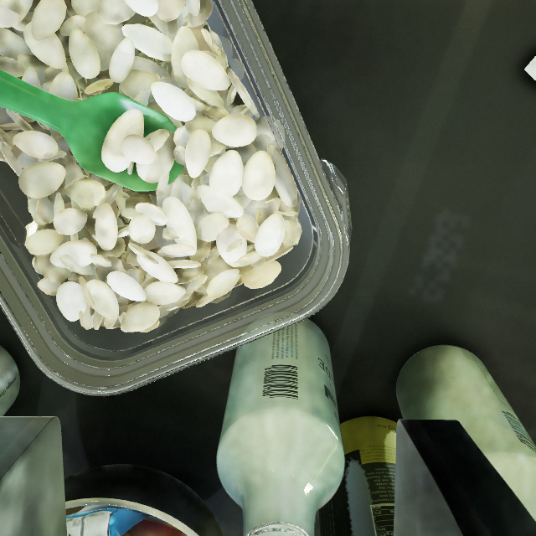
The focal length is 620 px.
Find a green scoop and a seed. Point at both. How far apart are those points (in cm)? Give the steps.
Green scoop: pixel (59, 115), depth ≈ 23.4 cm
Seed: pixel (107, 304), depth ≈ 25.8 cm
Gap in the image plane ≈ 7.4 cm
Depth gap = 25.8 - 23.4 = 2.4 cm
Straight-line distance = √(gap in the image plane² + depth gap²) = √(7.4² + 2.4²) = 7.8 cm
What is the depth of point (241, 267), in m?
0.260
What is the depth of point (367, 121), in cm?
28.4
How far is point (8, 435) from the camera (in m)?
0.071
